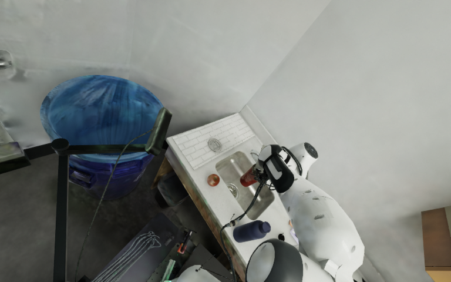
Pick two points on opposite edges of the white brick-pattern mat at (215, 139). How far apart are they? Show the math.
Actual size ≈ 21.8 cm
Opposite edges: (206, 124), (223, 153)
Size in the image = sqrt((223 - 206)^2 + (153 - 124)^2) = 34 px
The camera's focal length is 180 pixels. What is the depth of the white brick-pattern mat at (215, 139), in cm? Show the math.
Depth = focal length * actual size / size in the image = 180 * 21.8 / 34 = 115.4 cm
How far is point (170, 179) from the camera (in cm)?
150.8
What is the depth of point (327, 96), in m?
0.952
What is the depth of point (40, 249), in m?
1.151
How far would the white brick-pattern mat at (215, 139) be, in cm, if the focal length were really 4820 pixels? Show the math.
Depth = focal length * actual size / size in the image = 4820 * 21.8 / 34 = 3090.5 cm
